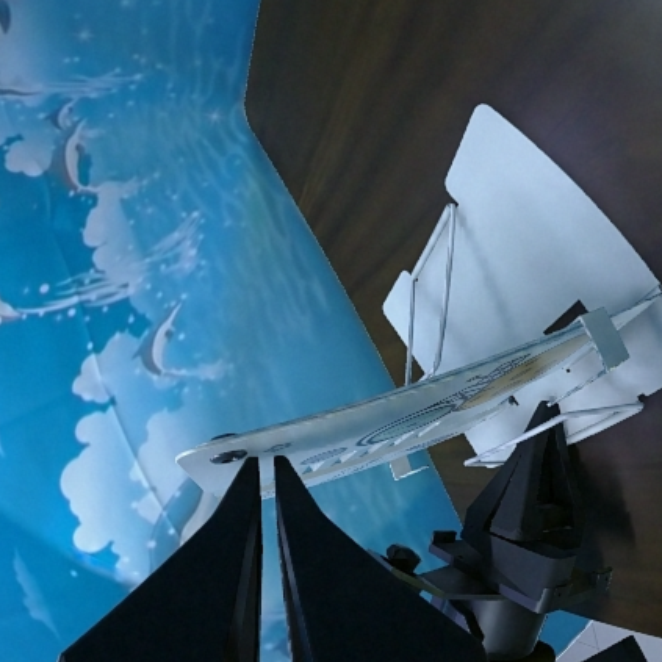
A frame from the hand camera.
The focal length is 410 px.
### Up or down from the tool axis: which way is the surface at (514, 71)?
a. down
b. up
b. up

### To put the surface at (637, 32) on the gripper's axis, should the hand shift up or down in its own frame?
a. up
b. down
a. up

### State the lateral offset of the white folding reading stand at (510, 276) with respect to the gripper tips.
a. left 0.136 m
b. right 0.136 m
b. right 0.136 m

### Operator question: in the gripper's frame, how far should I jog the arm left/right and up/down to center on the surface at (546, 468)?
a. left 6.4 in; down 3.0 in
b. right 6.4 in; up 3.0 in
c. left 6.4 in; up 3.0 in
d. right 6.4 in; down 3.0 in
d. right 6.4 in; down 3.0 in

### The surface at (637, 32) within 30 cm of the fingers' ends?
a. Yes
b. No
a. Yes

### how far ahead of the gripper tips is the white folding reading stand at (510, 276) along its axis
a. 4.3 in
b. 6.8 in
a. 4.3 in

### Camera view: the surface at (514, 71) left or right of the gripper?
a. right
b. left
a. right

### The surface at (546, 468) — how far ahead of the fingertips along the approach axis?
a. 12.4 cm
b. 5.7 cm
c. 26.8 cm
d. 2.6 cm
b. 5.7 cm

